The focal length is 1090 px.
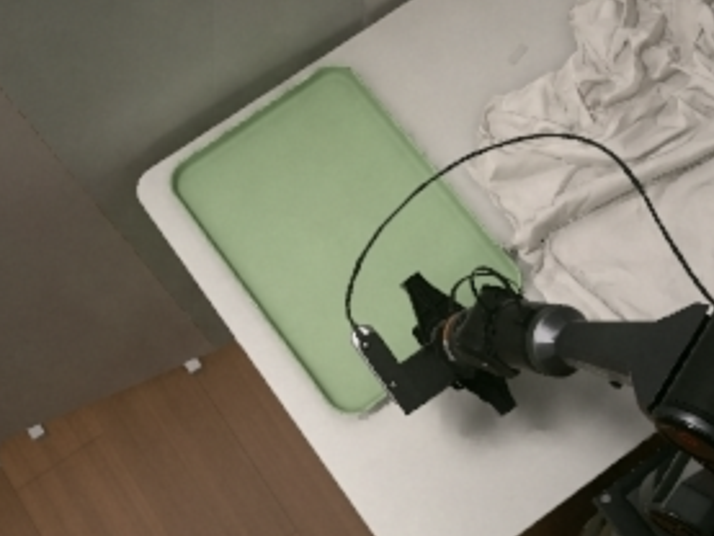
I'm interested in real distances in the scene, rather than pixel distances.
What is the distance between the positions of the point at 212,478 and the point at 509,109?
967 millimetres

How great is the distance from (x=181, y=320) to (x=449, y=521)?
30.43 inches

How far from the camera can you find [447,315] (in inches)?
39.92

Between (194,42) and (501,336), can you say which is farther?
(194,42)

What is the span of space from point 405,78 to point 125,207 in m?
0.39

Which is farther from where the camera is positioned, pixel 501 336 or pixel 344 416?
pixel 344 416

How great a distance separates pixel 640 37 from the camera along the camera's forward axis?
4.182 ft

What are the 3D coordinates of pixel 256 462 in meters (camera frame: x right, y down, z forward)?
(-0.178, 0.346, 1.936)

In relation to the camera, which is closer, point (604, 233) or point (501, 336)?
point (501, 336)

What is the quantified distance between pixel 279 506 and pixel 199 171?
809mm

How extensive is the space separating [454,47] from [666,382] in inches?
27.90

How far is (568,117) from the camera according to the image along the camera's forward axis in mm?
1262

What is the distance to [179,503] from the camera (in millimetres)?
1923

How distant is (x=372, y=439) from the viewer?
3.863 feet

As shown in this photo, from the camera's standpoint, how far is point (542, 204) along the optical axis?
1.24 meters

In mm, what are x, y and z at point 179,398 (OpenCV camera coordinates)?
(-321, 237, 1988)

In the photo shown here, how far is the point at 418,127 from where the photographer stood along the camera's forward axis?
1298 millimetres

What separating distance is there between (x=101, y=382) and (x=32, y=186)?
70.9 cm

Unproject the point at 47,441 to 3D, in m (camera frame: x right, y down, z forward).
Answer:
(-0.555, 0.314, 1.980)

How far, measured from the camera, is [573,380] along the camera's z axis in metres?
1.18

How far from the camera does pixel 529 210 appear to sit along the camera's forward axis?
1.25 meters
